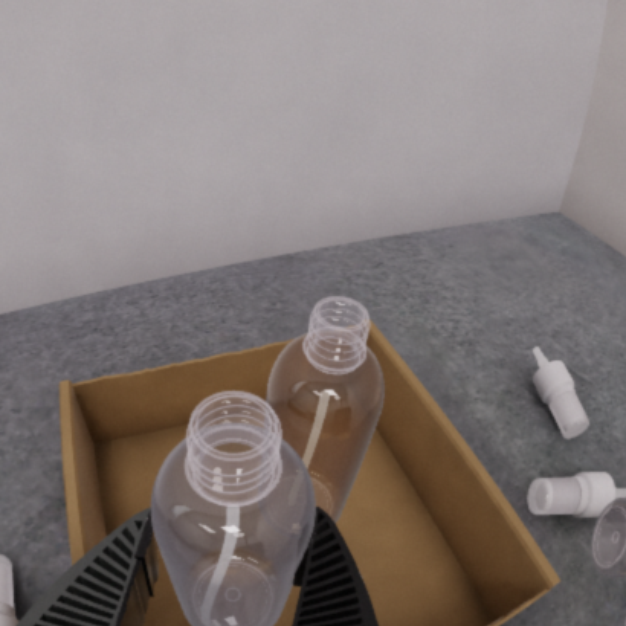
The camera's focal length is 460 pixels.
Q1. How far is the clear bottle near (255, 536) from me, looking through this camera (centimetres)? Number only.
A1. 8

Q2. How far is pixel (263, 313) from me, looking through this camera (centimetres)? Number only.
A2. 30

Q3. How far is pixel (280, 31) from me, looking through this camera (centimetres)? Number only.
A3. 26

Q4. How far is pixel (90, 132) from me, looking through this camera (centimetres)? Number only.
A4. 24

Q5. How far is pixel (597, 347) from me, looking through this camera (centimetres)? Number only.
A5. 31

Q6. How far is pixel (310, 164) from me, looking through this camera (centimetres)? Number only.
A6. 33

